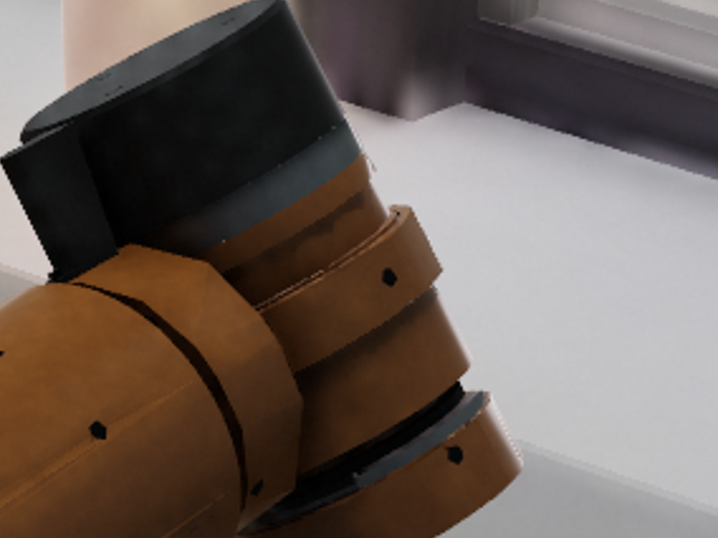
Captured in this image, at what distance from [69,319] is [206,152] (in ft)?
0.208

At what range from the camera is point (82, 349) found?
1.593m

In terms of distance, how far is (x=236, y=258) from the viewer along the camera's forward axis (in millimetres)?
1641

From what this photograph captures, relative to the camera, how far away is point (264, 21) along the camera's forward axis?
1.649 meters

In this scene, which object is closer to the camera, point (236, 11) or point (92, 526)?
point (92, 526)

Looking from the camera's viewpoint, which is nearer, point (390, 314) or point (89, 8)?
point (390, 314)

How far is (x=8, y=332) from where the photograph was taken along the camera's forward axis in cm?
159.9

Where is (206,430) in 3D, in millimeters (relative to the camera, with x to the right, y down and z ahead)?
(-38, 40, 1600)

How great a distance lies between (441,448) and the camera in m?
1.657

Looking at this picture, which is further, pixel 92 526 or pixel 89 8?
pixel 89 8

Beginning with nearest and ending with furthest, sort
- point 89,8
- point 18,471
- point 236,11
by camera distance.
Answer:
point 18,471, point 236,11, point 89,8

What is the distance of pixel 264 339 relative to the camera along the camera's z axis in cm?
162.5

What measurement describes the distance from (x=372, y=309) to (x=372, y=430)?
0.031 m

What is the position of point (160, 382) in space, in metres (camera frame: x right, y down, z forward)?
(-0.049, 0.028, 1.596)

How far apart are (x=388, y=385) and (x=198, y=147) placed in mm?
78

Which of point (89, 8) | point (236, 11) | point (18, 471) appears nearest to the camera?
point (18, 471)

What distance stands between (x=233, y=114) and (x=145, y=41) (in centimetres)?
109.7

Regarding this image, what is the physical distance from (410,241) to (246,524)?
0.086 metres

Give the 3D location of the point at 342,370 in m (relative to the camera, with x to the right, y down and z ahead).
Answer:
(-0.004, 0.026, 1.647)

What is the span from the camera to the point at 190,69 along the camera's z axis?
163.5 centimetres

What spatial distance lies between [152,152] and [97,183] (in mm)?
18

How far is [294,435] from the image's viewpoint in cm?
163.5

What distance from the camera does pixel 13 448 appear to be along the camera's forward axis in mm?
1564
